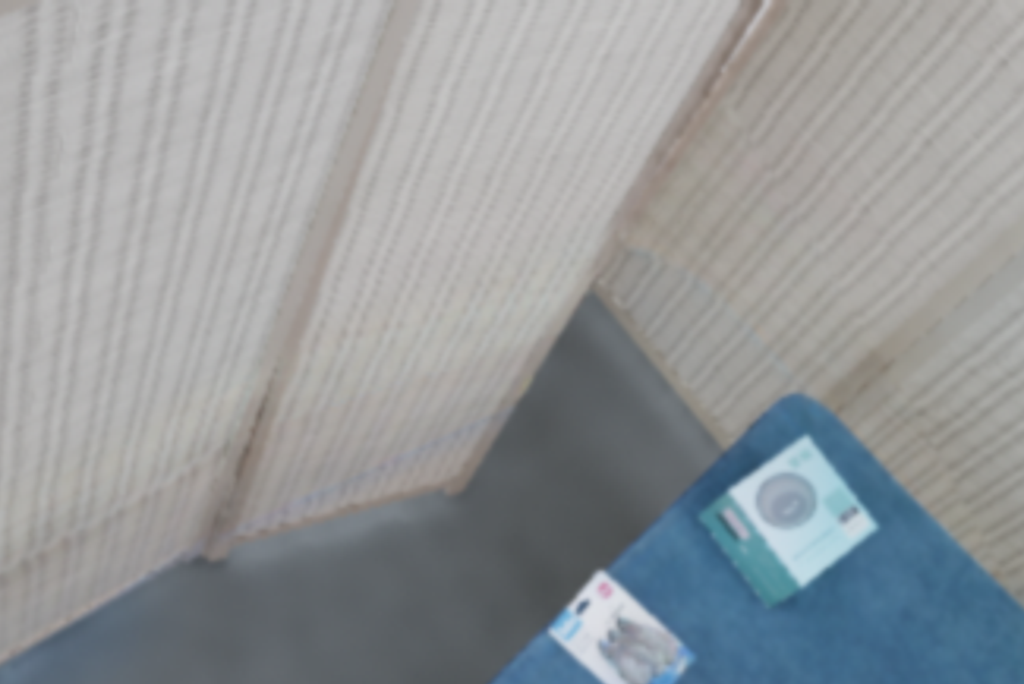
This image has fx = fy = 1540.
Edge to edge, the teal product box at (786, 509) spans 0.19 meters.
